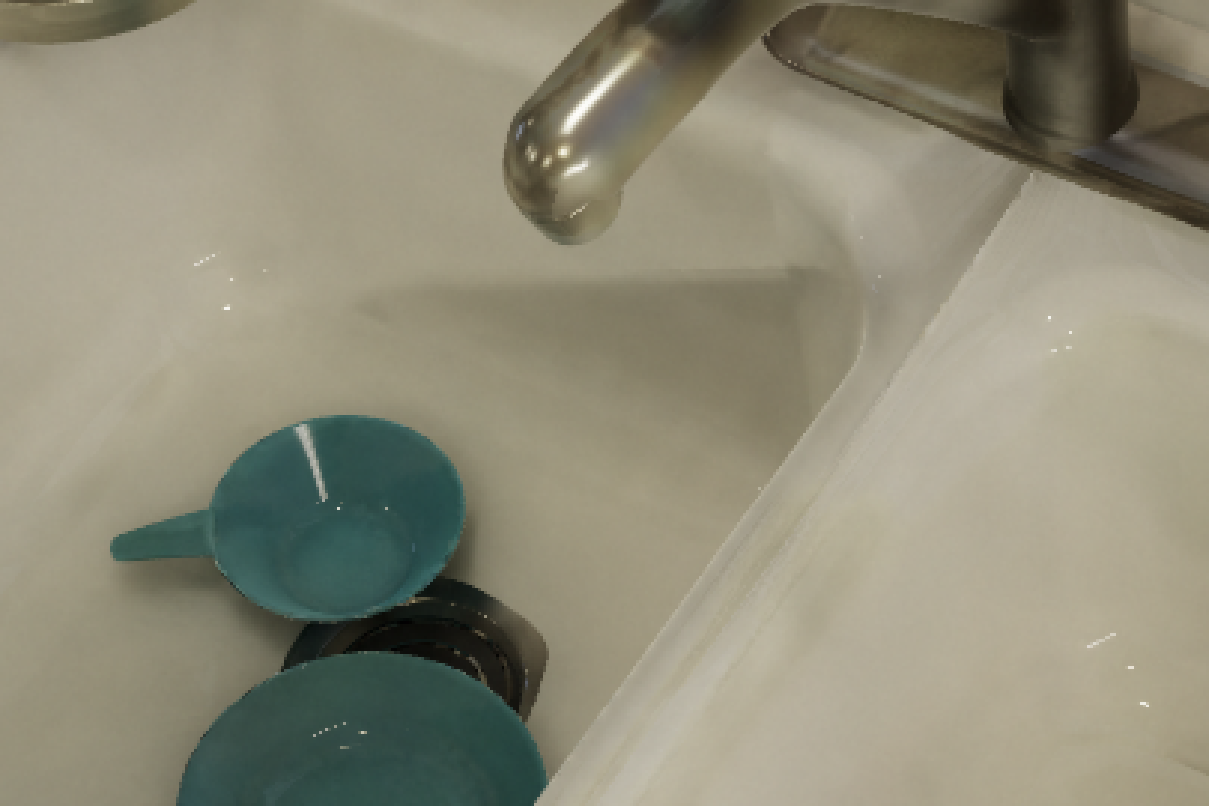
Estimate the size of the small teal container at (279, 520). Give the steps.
Physical size ≈ 11.6 cm
Edge pixels: (173, 517), (465, 517)
Size in pixels = 465 - 173 = 292 px
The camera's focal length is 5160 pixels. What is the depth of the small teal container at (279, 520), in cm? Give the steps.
Depth = focal length · physical size / size in pixels = 5160 · 11.6 / 292 = 205.0 cm
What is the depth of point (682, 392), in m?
2.04
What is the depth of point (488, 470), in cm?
207.6
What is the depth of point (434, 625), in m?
2.05
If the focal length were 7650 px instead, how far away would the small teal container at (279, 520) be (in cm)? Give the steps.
Depth = focal length · physical size / size in pixels = 7650 · 11.6 / 292 = 303.9 cm
